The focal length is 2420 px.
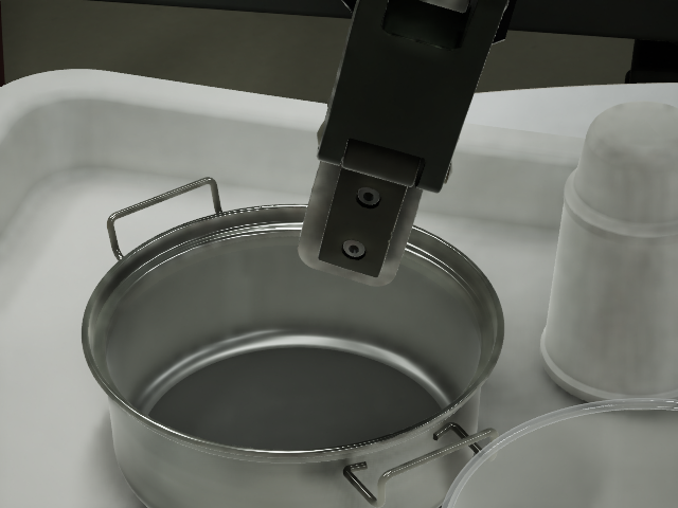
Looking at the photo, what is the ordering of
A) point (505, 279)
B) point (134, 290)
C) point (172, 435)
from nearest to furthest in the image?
point (172, 435) → point (134, 290) → point (505, 279)

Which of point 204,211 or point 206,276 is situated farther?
point 204,211

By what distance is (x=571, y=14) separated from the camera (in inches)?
30.86

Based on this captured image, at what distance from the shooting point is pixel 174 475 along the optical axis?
0.55 meters

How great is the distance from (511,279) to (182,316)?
0.10 m

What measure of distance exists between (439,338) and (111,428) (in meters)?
0.09

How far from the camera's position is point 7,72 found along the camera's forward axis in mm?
2203

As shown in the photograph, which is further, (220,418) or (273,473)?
(220,418)

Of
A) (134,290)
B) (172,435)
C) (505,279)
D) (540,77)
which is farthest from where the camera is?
(540,77)

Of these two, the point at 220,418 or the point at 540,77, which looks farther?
the point at 540,77

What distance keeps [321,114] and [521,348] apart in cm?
9.4

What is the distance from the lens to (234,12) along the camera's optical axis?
7.525 feet

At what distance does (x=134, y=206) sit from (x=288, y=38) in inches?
65.10

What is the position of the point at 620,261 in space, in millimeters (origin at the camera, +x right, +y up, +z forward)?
(68, -2, 583)

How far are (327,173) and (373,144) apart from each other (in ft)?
0.12

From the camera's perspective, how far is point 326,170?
1.612 feet

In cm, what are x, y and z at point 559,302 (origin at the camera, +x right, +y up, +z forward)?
(5.5, -1.2, 60.4)

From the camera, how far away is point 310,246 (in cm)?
50.5

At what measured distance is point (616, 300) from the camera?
0.59 metres

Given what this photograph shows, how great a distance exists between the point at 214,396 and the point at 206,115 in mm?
103

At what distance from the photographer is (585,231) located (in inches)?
23.07

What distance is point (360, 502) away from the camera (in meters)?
0.55

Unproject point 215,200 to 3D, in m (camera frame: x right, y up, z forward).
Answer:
(-0.032, 0.014, 0.621)
